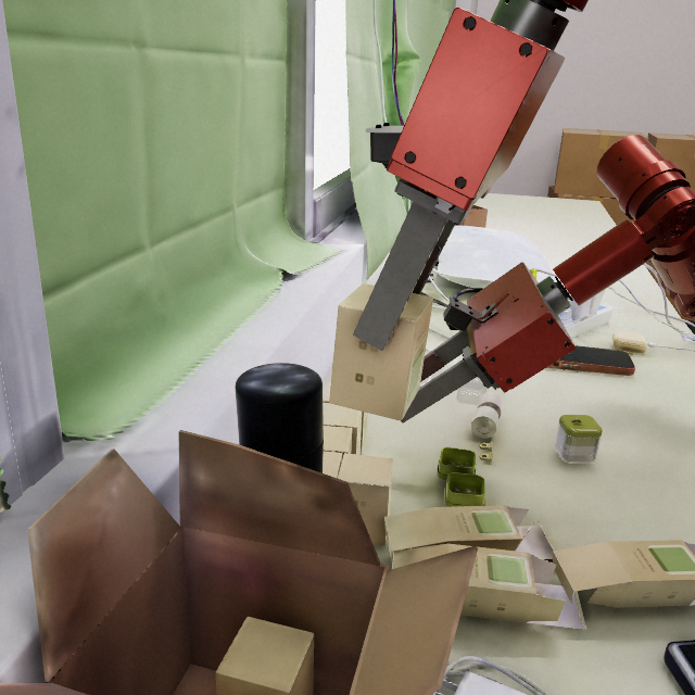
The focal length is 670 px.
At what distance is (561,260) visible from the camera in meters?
1.65

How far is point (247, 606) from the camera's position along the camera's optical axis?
47.1 centimetres

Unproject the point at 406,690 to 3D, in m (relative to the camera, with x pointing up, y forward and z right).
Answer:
(-0.152, 0.298, 0.026)

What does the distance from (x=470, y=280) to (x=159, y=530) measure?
0.99 m

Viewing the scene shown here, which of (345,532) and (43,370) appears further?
(43,370)

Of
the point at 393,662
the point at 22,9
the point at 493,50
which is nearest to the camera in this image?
the point at 493,50

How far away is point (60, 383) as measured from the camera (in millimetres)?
563

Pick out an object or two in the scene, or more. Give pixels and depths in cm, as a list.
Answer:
- black phone (593, 357): 104.7 cm

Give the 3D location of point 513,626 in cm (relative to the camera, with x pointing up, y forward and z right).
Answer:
(-23.1, 55.4, 13.7)

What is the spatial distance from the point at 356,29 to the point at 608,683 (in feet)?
3.51

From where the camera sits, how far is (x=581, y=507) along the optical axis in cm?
70.9

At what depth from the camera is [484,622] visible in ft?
1.83

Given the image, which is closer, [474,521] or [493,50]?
[493,50]

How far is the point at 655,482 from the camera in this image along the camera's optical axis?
0.76 m

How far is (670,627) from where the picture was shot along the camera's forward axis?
22.02 inches

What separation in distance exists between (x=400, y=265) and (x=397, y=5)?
54.33 inches

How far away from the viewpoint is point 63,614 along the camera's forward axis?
353 mm

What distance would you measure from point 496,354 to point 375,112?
0.93m
